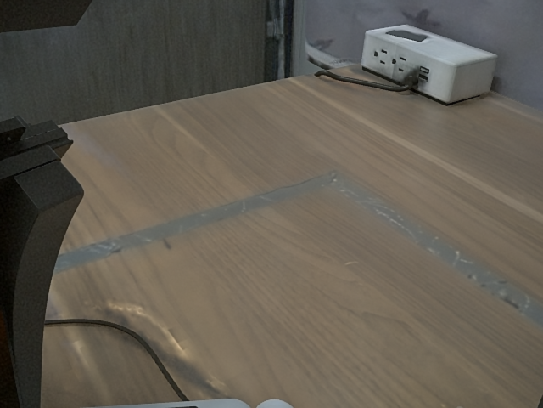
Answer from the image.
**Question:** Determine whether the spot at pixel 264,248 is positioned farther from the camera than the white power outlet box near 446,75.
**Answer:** No.

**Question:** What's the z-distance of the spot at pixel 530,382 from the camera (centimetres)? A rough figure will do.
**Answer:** 33 centimetres.

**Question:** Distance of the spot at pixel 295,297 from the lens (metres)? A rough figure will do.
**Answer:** 0.38 metres.

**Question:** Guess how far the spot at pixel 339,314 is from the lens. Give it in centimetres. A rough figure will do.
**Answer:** 37 centimetres.

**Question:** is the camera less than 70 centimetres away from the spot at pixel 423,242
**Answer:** Yes.

